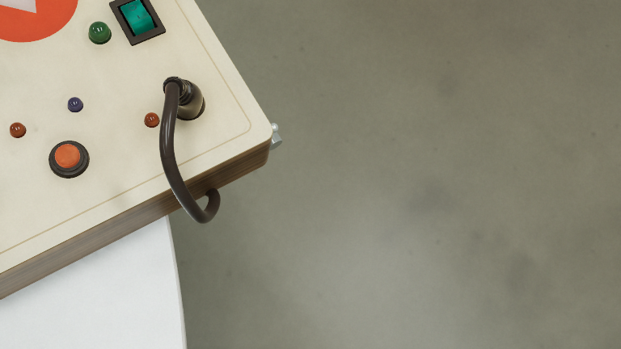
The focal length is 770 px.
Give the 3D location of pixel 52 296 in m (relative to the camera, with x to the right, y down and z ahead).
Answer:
(-0.097, 0.046, 0.289)

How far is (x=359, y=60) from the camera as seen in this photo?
3.891ft

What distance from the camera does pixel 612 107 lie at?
1214mm

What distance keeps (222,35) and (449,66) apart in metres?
0.356

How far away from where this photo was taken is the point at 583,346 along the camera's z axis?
3.514 feet

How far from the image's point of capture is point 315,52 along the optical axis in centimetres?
118.1

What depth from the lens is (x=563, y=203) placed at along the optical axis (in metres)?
1.145

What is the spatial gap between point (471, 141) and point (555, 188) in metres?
0.144

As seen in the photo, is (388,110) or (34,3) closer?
(34,3)

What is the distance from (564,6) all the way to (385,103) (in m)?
0.368

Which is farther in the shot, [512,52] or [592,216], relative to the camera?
[512,52]

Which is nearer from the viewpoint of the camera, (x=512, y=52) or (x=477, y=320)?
(x=477, y=320)

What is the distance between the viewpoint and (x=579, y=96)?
121.3 centimetres

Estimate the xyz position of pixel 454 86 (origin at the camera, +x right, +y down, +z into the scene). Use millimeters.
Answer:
(223, -138, 1191)

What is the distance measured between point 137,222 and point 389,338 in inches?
31.29

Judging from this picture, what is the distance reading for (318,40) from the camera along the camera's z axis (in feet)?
3.901

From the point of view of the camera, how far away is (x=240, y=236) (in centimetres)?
106.5
